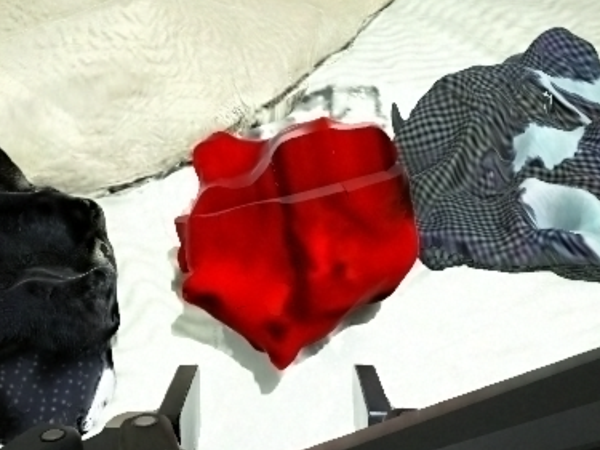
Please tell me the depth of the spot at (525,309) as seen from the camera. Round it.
Depth: 19 in.
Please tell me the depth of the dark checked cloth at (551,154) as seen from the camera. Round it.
Depth: 21 in.
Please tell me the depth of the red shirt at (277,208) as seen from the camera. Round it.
Depth: 16 in.
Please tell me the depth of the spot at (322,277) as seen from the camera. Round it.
Depth: 15 in.
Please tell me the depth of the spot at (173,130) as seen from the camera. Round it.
Depth: 21 in.
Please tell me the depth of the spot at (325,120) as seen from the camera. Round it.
Depth: 16 in.
